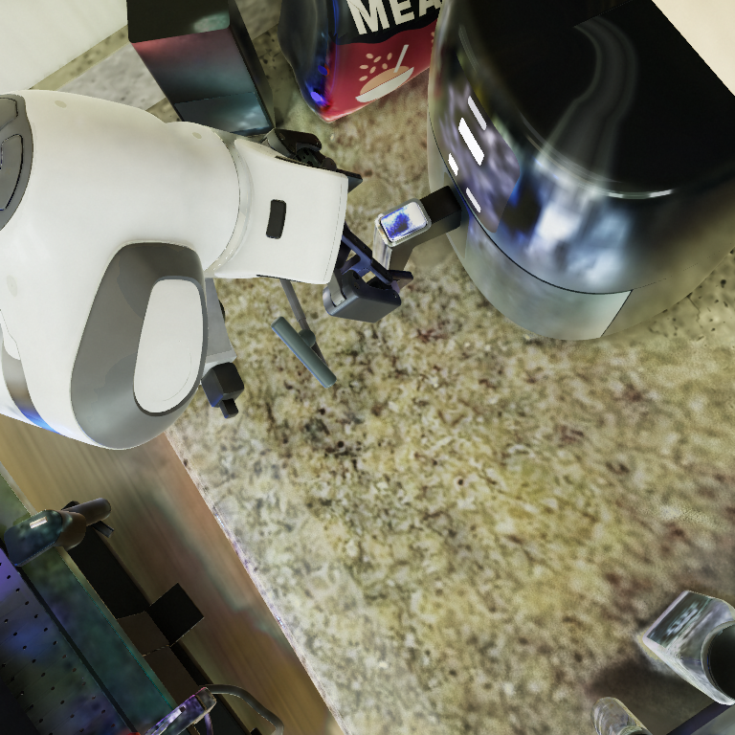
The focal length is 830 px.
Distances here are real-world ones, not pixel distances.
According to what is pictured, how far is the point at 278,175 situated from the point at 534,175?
16.8cm

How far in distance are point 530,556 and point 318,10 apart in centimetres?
53.8

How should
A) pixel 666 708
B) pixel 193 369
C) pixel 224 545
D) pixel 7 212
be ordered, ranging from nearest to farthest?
pixel 7 212 → pixel 193 369 → pixel 666 708 → pixel 224 545

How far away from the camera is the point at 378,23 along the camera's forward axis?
75.1 cm

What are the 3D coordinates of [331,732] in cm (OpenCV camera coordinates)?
(-7.0, 71.2, 161.8)

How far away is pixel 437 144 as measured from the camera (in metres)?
0.664

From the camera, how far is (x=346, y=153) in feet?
2.818

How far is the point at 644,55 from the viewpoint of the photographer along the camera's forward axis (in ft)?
1.658

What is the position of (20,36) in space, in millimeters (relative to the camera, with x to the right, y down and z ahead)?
(-308, -293, 736)

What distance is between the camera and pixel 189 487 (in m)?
1.736

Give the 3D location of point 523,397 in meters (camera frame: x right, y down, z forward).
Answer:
(0.149, 0.029, 0.794)

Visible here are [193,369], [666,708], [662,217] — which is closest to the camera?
[193,369]

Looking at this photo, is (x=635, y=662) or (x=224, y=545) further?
(x=224, y=545)

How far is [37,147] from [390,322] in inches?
19.34

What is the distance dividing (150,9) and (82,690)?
27.62 inches

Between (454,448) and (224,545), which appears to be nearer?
(454,448)

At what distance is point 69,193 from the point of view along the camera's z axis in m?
0.372

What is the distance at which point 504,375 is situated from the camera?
79.9cm

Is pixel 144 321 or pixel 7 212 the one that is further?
pixel 144 321

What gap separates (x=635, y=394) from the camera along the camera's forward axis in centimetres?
78.4

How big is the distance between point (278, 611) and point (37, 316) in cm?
47.0

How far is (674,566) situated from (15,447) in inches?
57.81

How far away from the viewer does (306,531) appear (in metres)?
0.791
